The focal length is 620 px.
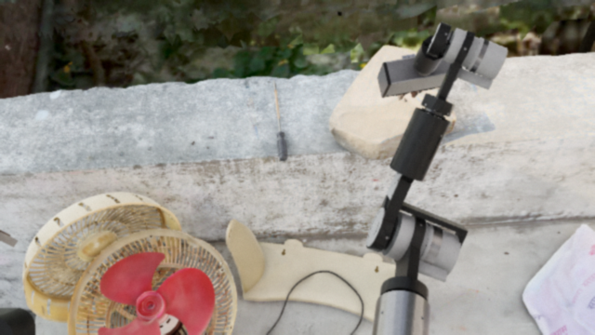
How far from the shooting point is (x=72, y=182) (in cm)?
145.8

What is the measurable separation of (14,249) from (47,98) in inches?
18.17

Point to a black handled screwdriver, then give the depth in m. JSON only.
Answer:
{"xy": [282, 144], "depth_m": 1.390}

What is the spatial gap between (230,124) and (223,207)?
235mm

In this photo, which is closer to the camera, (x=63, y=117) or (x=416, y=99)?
(x=416, y=99)

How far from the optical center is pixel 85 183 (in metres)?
1.46

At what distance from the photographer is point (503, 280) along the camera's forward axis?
1.60 metres

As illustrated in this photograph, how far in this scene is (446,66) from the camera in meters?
1.14

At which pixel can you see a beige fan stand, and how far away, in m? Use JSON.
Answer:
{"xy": [265, 277], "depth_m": 1.624}

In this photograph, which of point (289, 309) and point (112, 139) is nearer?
point (112, 139)

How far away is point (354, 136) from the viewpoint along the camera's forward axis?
4.431 feet

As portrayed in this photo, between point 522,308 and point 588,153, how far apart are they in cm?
41.8

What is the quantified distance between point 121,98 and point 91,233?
33.5 cm

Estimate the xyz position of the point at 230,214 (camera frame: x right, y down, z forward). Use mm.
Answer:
(-174, 121, 1602)

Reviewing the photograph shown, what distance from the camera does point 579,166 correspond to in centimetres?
147.5

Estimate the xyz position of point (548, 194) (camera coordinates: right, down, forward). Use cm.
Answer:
(63.7, 6.9, 157.6)

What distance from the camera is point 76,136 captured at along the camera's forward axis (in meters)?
1.47

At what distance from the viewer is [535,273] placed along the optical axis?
160.5 centimetres

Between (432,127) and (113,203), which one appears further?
(113,203)
